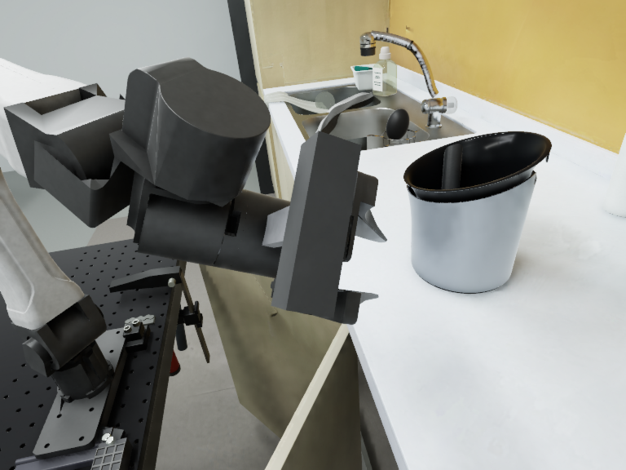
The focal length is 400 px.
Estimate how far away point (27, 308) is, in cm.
43.5
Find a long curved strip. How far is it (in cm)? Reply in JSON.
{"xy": [360, 101], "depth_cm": 152.8}
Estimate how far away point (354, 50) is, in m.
1.847
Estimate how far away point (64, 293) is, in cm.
46.4
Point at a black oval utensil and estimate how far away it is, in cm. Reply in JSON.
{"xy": [396, 120], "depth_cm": 117.3}
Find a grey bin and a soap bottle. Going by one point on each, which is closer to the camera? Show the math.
Grey bin: pixel (453, 260), depth ≈ 53.0 cm
Soap bottle: pixel (383, 88), depth ≈ 155.1 cm
Depths: 53.0 < 155.1
Closer: grey bin
